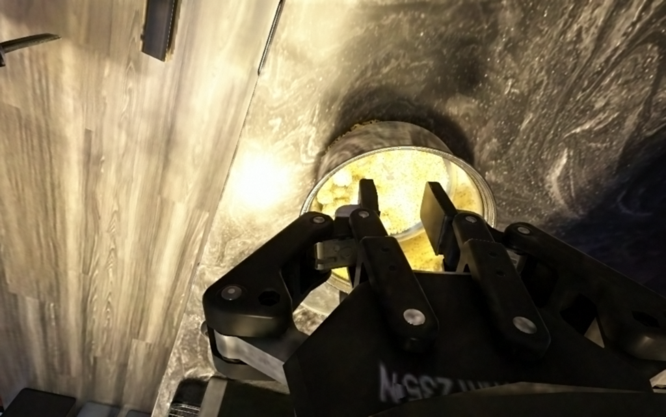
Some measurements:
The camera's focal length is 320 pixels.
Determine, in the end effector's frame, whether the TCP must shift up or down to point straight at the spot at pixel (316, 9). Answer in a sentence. Go up.
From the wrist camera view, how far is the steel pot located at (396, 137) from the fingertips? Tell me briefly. Looks like 11.3 cm.
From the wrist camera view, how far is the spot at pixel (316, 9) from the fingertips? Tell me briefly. Looks like 20.1 cm.
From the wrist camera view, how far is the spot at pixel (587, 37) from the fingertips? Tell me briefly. Looks like 26.6 cm.
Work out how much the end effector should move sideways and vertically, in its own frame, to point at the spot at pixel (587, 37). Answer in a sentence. Go 18.7 cm to the right and 7.6 cm up.
